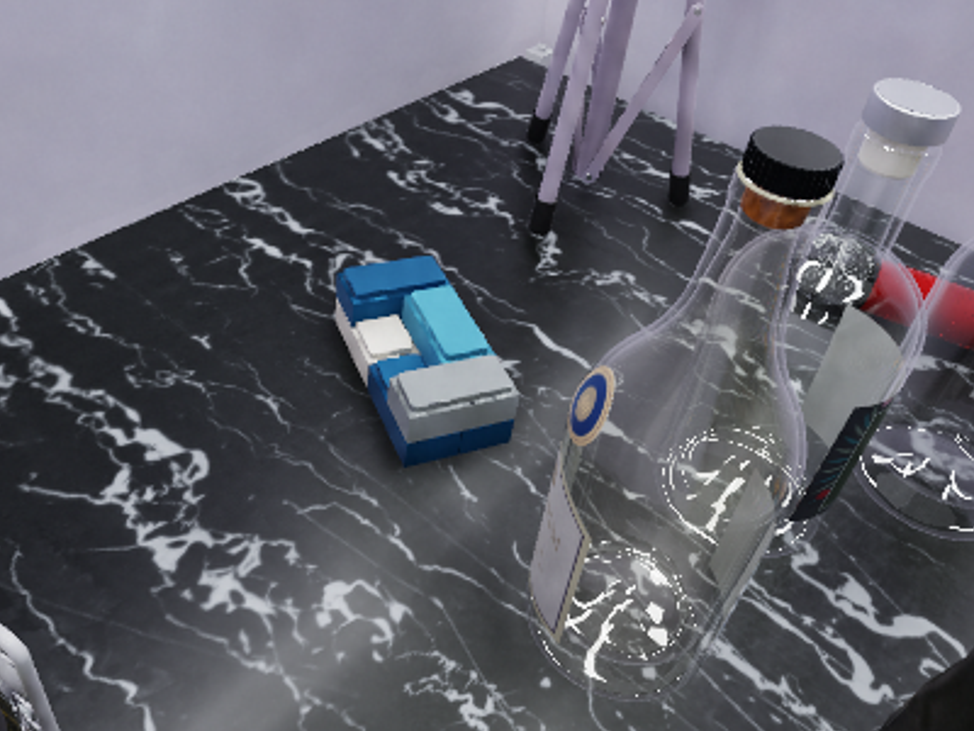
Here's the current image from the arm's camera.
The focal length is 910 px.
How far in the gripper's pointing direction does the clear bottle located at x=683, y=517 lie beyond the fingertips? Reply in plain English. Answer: Measured along the approach axis, the fingertips are short of the clear bottle located at x=683, y=517 by 23.3 centimetres.
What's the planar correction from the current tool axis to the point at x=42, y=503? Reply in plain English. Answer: In the gripper's own frame, pointing the fingers straight at the point at x=42, y=503 calls for a shift of 19.5 centimetres left and 7.6 centimetres down.
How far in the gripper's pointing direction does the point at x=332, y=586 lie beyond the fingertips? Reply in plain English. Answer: Measured along the approach axis, the fingertips are short of the point at x=332, y=586 by 34.5 centimetres.
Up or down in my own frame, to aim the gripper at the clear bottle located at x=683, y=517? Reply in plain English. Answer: For pointing at the clear bottle located at x=683, y=517, the required vertical shift in the gripper's frame is down.
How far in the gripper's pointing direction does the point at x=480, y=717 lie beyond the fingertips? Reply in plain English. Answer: Measured along the approach axis, the fingertips are short of the point at x=480, y=717 by 30.1 centimetres.
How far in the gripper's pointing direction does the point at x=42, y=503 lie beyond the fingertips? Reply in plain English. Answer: Measured along the approach axis, the fingertips are short of the point at x=42, y=503 by 36.5 centimetres.
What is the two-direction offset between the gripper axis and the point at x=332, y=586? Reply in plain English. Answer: To center the point at x=332, y=586 on the tool axis, the gripper moves 4.9 centimetres left and 11.1 centimetres down.
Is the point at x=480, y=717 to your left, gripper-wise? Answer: No
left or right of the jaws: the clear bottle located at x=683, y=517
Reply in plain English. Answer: With respect to the fingers, the clear bottle located at x=683, y=517 is located on the right.
